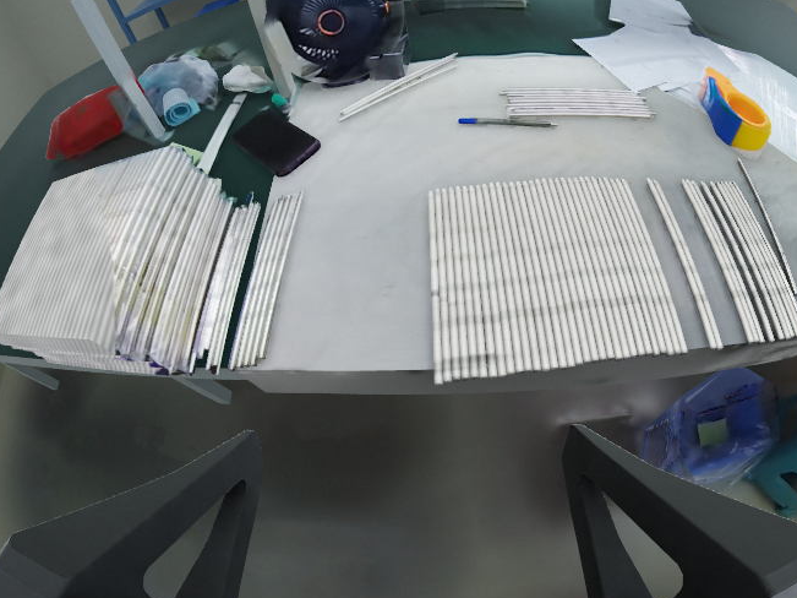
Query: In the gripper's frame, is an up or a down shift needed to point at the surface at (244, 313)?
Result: down
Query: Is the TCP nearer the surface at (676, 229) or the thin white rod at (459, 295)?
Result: the thin white rod at (459, 295)
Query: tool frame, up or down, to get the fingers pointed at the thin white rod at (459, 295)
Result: down
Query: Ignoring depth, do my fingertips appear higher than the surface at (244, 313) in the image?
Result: no
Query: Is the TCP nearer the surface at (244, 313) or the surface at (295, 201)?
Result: the surface at (244, 313)
